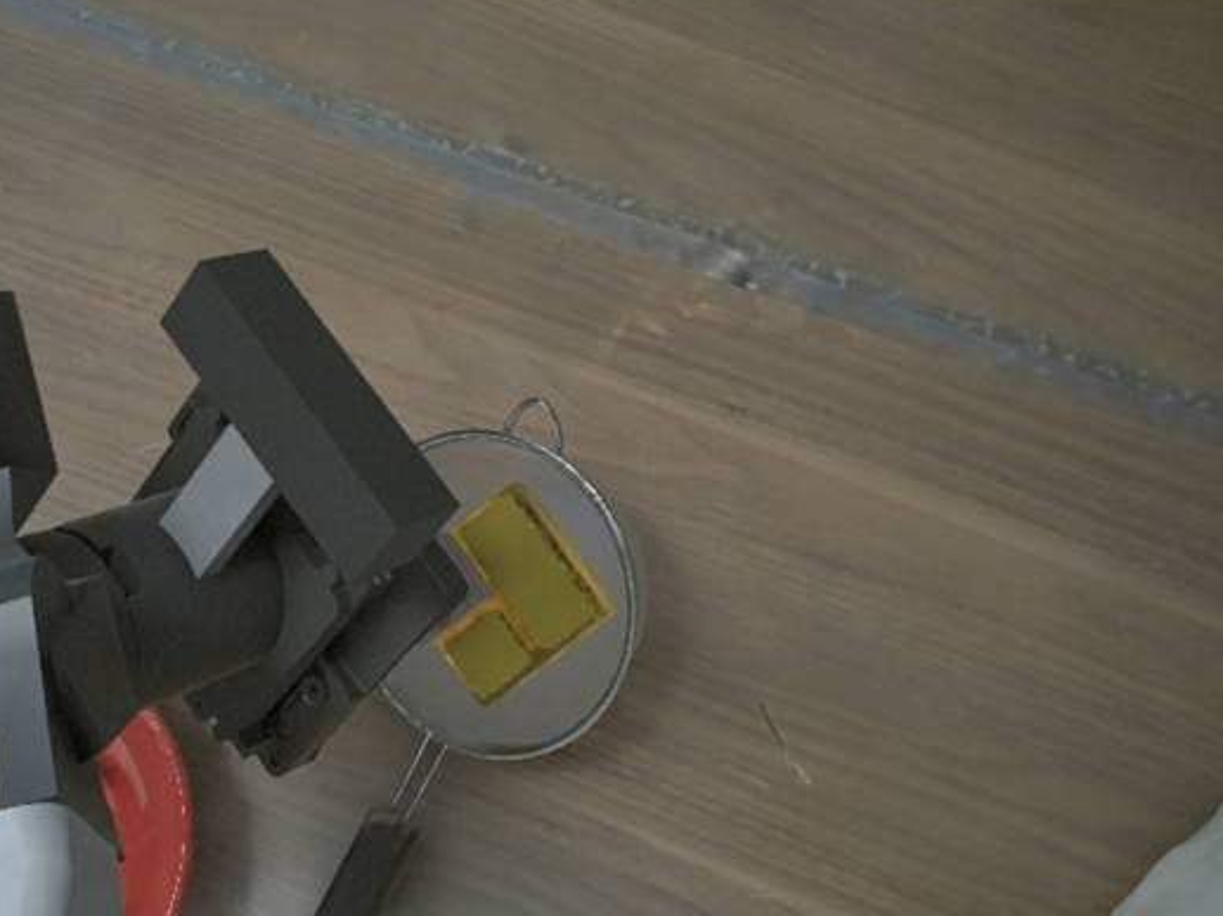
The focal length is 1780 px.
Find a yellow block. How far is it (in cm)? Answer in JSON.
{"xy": [528, 609], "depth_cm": 69.2}
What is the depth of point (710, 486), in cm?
76.2
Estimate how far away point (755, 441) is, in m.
0.768
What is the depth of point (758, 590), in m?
0.745
